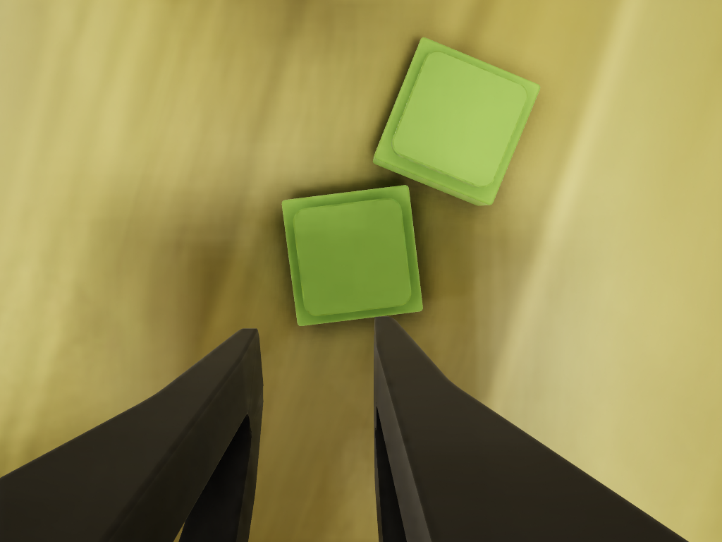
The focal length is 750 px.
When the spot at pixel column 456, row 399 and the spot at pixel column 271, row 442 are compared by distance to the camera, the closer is the spot at pixel column 456, row 399.
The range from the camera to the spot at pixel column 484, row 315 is 8.2 in.
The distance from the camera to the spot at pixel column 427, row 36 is 7.9 in.
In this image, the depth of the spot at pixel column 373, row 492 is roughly 8.3 in.
